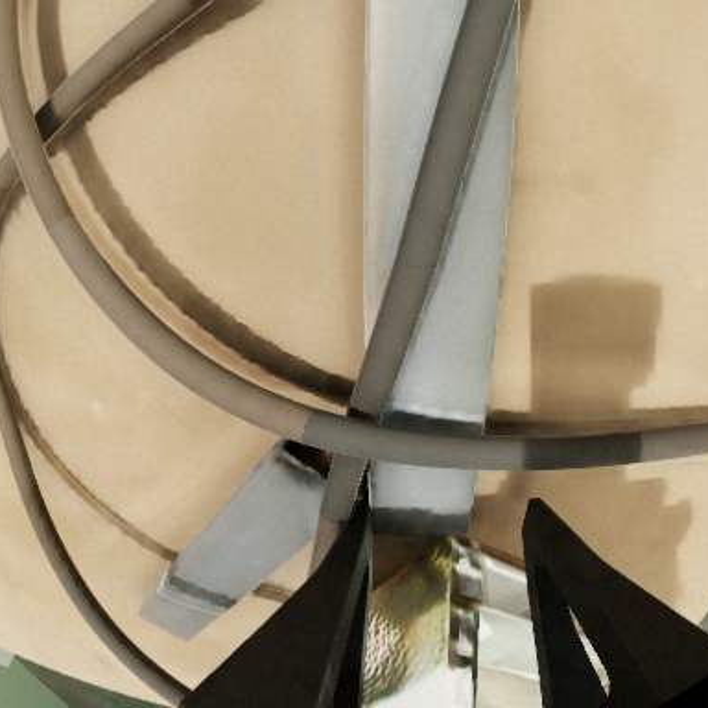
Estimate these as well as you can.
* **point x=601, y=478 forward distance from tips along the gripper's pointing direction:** 0.006 m
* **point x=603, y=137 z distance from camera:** 0.084 m
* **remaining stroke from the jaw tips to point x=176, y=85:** 0.010 m
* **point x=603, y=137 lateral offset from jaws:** right 0.028 m
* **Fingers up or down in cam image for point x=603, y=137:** up
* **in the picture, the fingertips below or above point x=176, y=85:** below
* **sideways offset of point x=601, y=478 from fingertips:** right 0.044 m
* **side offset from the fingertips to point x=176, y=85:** left 0.058 m
